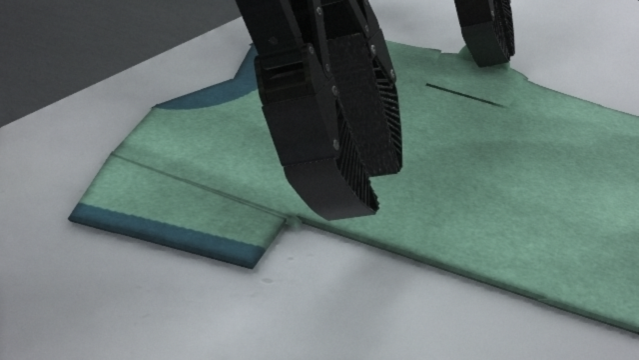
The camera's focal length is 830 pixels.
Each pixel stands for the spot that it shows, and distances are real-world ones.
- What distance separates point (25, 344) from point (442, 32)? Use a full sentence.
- The direct distance between point (25, 344) and point (442, 32) works out to 55.2 cm.
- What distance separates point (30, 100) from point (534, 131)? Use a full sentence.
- The direct distance between point (30, 100) and point (534, 131) works out to 186.5 cm.
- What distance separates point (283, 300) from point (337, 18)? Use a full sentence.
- The direct distance between point (283, 300) and point (337, 18) works out to 14.1 cm.
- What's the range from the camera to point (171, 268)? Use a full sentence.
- The z-distance from the camera to point (171, 268) is 41.0 cm.
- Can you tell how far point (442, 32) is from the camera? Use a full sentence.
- Point (442, 32) lies at roughly 79.7 cm from the camera.
